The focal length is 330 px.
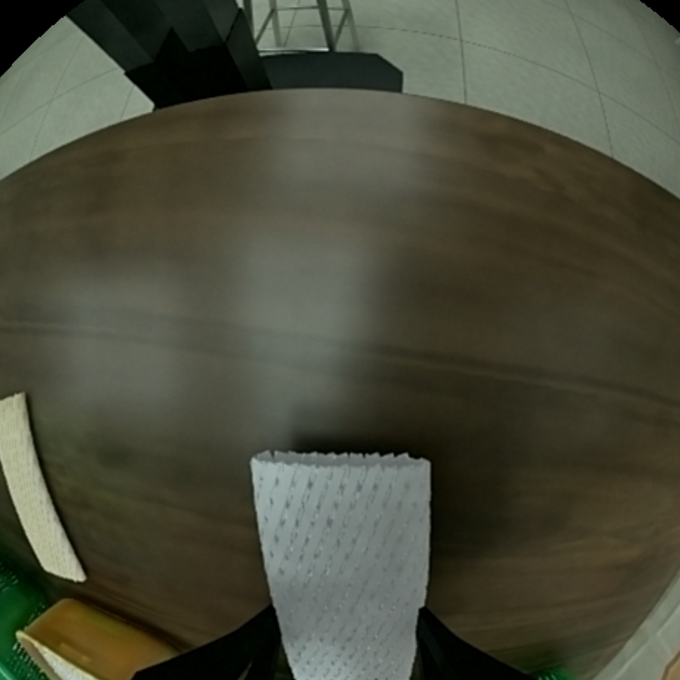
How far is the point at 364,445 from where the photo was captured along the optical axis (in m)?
0.130

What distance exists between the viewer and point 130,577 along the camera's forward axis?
14.2 cm

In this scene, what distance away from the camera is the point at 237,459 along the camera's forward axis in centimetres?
13.3

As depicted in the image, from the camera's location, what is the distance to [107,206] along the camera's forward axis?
5.04 inches

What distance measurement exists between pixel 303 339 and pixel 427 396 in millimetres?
55

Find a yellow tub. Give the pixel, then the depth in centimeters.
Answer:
[126, 654], 11.3 centimeters

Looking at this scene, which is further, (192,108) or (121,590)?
(121,590)

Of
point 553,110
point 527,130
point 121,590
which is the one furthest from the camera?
point 553,110

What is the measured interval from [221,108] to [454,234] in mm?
122

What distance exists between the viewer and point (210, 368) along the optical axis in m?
0.131

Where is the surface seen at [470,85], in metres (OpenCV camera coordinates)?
(0.402, -0.868, 0.806)

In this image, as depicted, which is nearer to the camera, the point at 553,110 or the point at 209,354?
the point at 209,354

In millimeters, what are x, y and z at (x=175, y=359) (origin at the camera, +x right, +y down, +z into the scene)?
(-72, 7, 131)

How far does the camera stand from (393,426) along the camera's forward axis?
0.423 ft

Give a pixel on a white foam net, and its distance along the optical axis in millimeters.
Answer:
[355, 561], 91 millimeters

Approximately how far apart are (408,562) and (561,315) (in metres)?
0.120

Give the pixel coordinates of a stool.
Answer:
(328, 28)

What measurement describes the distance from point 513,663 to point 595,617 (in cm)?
7.7

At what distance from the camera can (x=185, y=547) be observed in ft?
0.452

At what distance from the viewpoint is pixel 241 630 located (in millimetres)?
73
